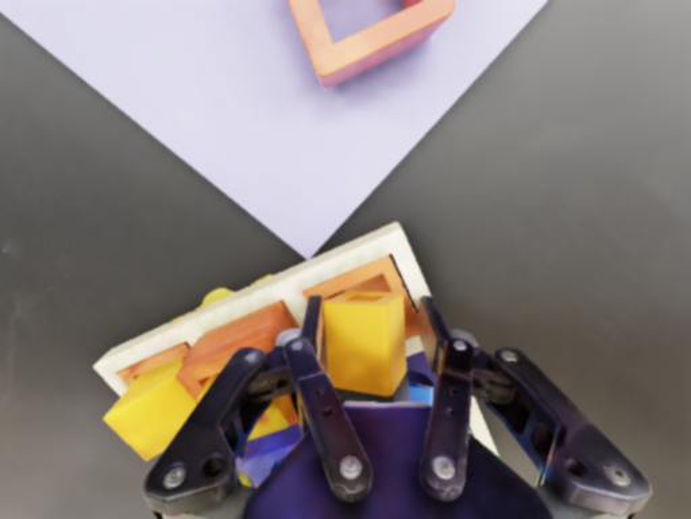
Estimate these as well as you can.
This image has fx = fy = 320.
Farther one, the surface at (516,287) or the red hollow block at (350,52)?
a: the surface at (516,287)
b: the red hollow block at (350,52)
a
Distance of the orange-red block at (275,311) from the lens?
a: 54.2 centimeters
b: 31.1 centimeters
c: 17.9 centimeters
d: 94.4 centimeters
c
Tell which is farther away: the surface at (597,284) or the surface at (487,381).
a: the surface at (597,284)
b: the surface at (487,381)
a
How far is the surface at (386,176) from me, looking through this camera?
a: 11.4 centimeters
b: 17.6 centimeters
b
Calculate the distance from the red hollow block at (350,52) to the surface at (516,287).
a: 16.2 centimeters
b: 70.1 centimeters
c: 7.8 centimeters
d: 33.7 centimeters
a
What's the depth of the surface at (545,366) in this frame?
a: 10.4 centimeters
b: 22.2 centimeters
b
Assess if the surface at (159,327) is at a larger distance from the camera than the surface at (385,383).
a: No
b: Yes
b
